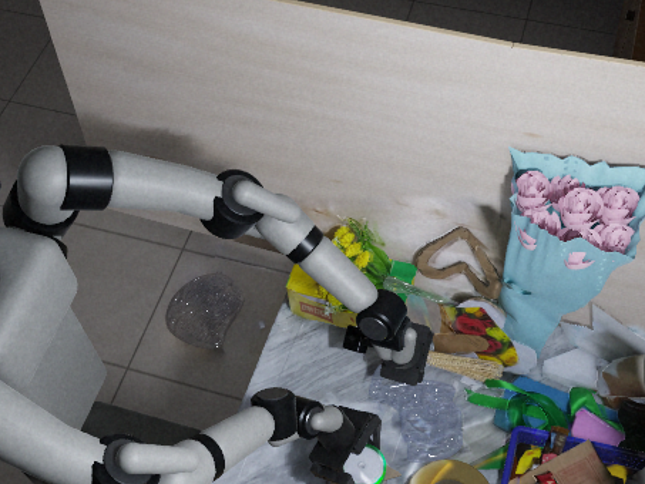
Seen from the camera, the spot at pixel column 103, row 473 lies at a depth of 1.04m.
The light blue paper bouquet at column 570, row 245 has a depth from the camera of 1.25m.
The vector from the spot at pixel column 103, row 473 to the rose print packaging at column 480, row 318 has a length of 0.75m.
